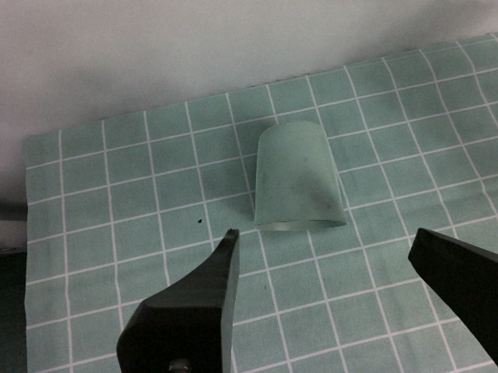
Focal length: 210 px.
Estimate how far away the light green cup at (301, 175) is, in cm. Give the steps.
Real size ~ 6.3 cm
Opposite edges: (256, 175), (336, 175)
Apparent size = 336 - 256 = 80 px
Distance = focal length * real size / apparent size = 210 * 6.3 / 80 = 16.5 cm
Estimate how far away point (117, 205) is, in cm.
21.5
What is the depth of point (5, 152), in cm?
25.5
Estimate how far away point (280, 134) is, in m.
0.17
